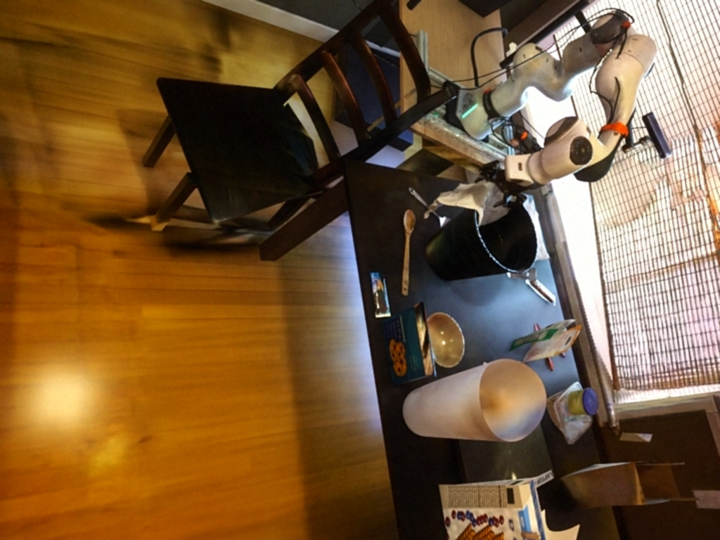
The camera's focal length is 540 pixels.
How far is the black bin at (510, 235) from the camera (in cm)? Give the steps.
Physical span ~ 34.5 cm
Edges: (426, 247), (536, 235)
Apparent span = sqrt((536 - 426)**2 + (247 - 235)**2) = 111 px
Depth = focal length * physical span / apparent span = 540 * 34.5 / 111 = 167.8 cm
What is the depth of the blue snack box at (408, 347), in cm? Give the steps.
Physical span ~ 19.1 cm
Edges: (403, 310), (414, 380)
Apparent span = sqrt((414 - 403)**2 + (380 - 310)**2) = 71 px
Depth = focal length * physical span / apparent span = 540 * 19.1 / 71 = 145.3 cm
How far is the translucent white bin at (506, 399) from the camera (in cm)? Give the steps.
Physical span ~ 36.4 cm
Edges: (409, 394), (546, 402)
Apparent span = sqrt((546 - 409)**2 + (402 - 394)**2) = 137 px
Depth = focal length * physical span / apparent span = 540 * 36.4 / 137 = 143.5 cm
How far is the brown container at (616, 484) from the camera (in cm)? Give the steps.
Physical span ~ 35.0 cm
Edges: (561, 490), (674, 479)
Apparent span = sqrt((674 - 561)**2 + (490 - 479)**2) = 114 px
Depth = focal length * physical span / apparent span = 540 * 35.0 / 114 = 165.8 cm
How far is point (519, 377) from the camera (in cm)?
143.7
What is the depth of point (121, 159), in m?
2.078
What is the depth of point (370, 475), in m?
2.280
